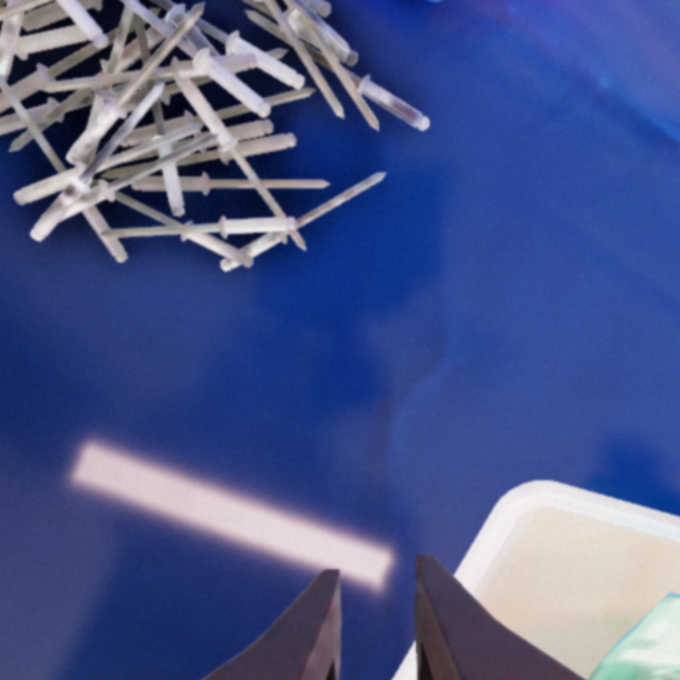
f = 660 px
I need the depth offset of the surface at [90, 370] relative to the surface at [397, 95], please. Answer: 2.7 centimetres.
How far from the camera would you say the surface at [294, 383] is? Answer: 18.2 centimetres.
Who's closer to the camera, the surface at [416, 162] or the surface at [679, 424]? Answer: The surface at [416, 162].
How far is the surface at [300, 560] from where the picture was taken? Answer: 20.4 centimetres.
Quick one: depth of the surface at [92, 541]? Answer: 20.2 centimetres.
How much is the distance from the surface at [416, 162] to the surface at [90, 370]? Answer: 10.2 centimetres.
